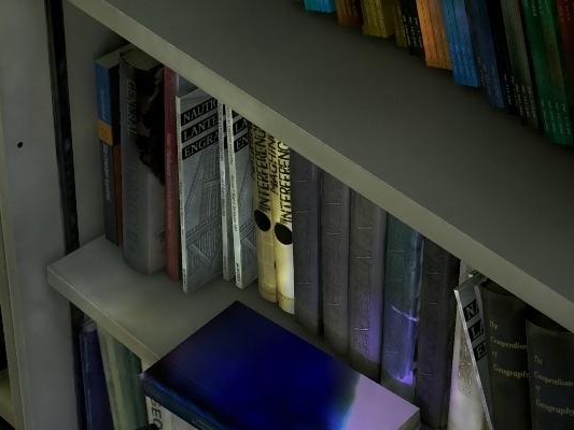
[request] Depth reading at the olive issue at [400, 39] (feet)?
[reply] about 4.2 feet
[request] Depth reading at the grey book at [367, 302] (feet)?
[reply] about 4.8 feet
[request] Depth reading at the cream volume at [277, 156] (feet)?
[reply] about 4.8 feet
